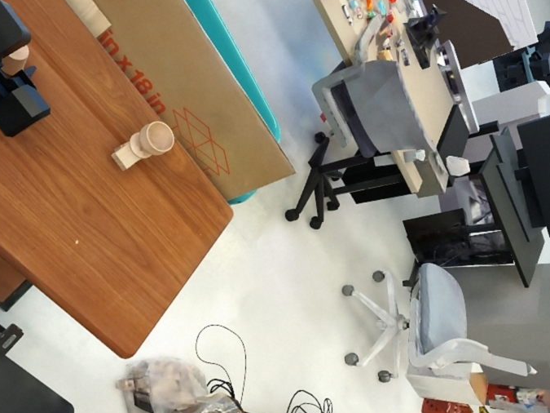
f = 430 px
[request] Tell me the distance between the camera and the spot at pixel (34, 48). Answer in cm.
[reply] ~64.1 centimeters
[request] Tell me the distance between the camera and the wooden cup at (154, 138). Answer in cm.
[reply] ~66.4 centimeters
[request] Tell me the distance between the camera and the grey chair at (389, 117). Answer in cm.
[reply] ~162.6 centimeters
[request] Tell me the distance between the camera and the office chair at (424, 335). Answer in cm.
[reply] ~203.7 centimeters
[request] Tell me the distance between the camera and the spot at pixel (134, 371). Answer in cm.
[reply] ~140.9 centimeters
